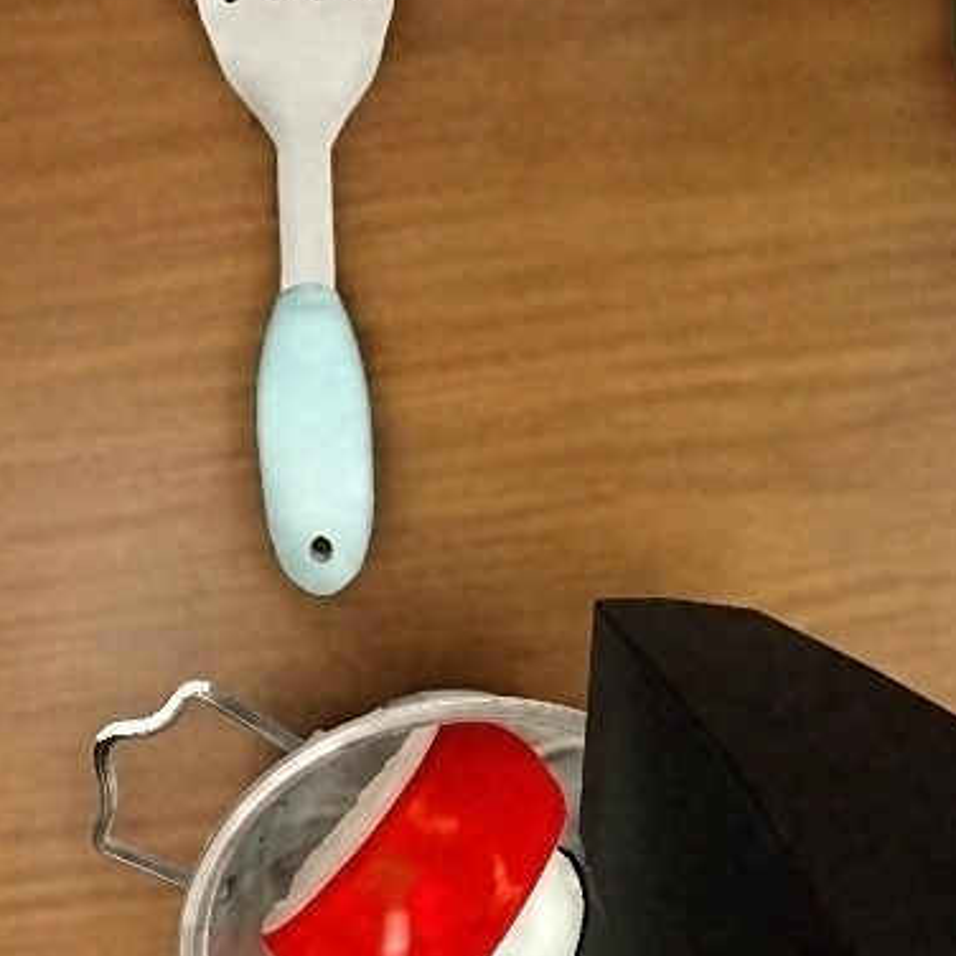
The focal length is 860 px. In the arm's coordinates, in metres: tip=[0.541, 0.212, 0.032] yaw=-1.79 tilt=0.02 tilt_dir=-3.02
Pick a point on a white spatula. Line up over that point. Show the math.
White spatula: at (306, 484)
Spot straight below the gripper: (312, 452)
Gap right in the image ≈ -0.001 m
Gap up in the image ≈ -0.005 m
Image right, in the arm's axes = (cos(yaw), sin(yaw)) = (cos(-1.79), sin(-1.79)) = (-0.217, -0.976)
Image up, in the arm's axes = (-sin(yaw), cos(yaw)) = (0.976, -0.217)
Move = gap right × image right + gap up × image up = -0.001 × (-0.217, -0.976) + (-0.005) × (0.976, -0.217) = (-0.005, 0.002) m
New position = tip + move = (0.541, 0.212) + (-0.005, 0.002) = (0.536, 0.214) m
Length of the move = √((-0.005)² + 0.002²) = 0.005 m
Lined up to begin with (within 0.02 m)? 0.005 < 0.02, so yes
